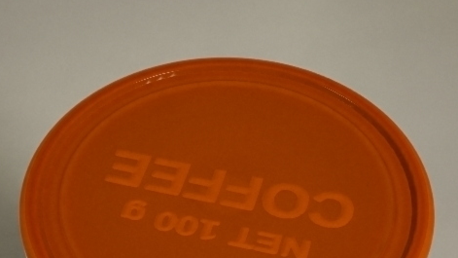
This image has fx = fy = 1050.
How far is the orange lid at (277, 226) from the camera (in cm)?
18.5
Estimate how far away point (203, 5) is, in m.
0.44
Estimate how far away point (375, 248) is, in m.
0.18
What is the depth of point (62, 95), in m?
0.40
